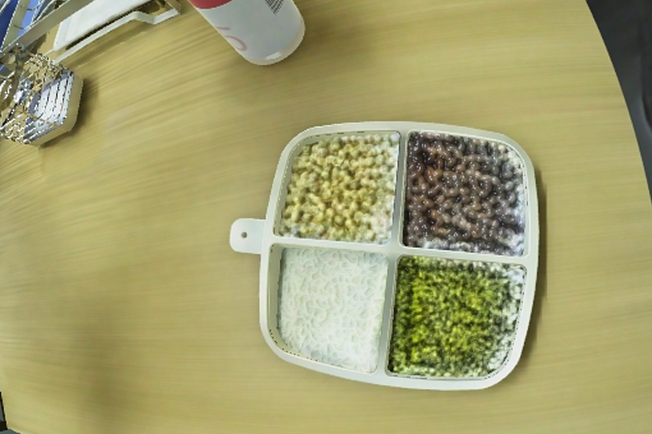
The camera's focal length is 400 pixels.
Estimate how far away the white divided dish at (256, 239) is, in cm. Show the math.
Actual size ≈ 16.5 cm
Edges: (375, 384), (392, 121)
Apparent size = √((392 - 375)² + (384 - 121)²) = 264 px
Distance from the camera = focal length · actual size / apparent size = 400 · 16.5 / 264 = 25.0 cm
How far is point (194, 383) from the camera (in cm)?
29.4
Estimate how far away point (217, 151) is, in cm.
30.7
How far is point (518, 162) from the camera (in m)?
0.228
